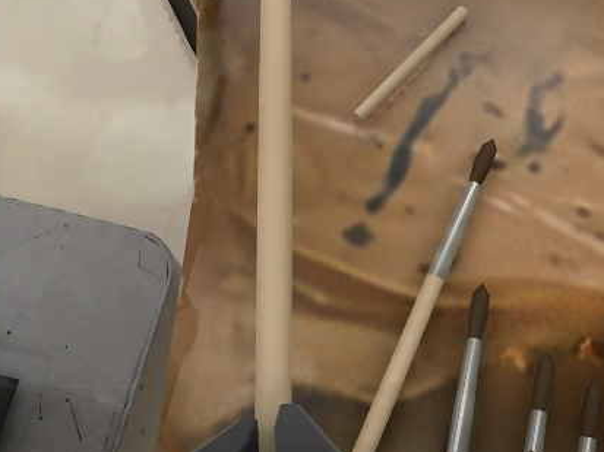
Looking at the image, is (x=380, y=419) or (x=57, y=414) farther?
(x=57, y=414)

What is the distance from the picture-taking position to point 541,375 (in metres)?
0.20

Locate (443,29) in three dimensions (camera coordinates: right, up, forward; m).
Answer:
(0.050, 0.069, 0.239)

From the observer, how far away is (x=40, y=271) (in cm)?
76.0

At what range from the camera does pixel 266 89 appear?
0.406 feet

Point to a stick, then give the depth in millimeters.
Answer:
(438,35), 238 millimeters

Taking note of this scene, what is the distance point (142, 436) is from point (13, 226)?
0.925 ft

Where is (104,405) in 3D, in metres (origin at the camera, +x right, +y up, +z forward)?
(-0.206, -0.188, 0.719)

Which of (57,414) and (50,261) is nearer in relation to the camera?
(57,414)

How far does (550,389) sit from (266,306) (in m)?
0.13

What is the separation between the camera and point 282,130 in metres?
0.12

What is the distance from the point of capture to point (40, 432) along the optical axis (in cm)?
71.1

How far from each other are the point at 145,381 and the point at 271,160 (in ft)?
2.20

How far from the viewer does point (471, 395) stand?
202 millimetres

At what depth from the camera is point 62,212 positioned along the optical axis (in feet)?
2.56

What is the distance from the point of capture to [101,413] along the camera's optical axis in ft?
2.35

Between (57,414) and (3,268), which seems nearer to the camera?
(57,414)

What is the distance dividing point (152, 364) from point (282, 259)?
0.68m
